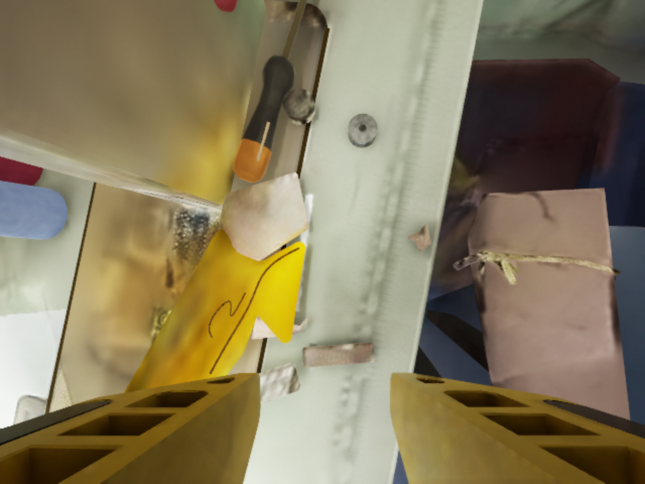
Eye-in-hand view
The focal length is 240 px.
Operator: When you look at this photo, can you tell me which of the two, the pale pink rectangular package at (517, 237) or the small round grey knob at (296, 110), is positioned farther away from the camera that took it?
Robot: The pale pink rectangular package.
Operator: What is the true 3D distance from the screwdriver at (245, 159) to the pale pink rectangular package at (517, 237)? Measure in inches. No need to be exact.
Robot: Around 18 in.
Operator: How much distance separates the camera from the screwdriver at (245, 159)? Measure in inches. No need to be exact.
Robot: Around 7 in.
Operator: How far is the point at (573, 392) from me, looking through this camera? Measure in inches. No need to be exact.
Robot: Around 15 in.
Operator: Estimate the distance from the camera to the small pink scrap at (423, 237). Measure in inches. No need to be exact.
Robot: Around 7 in.
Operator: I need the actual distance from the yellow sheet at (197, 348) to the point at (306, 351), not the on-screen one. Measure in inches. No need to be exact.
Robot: Around 3 in.
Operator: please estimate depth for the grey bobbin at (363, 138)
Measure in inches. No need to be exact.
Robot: Around 7 in.
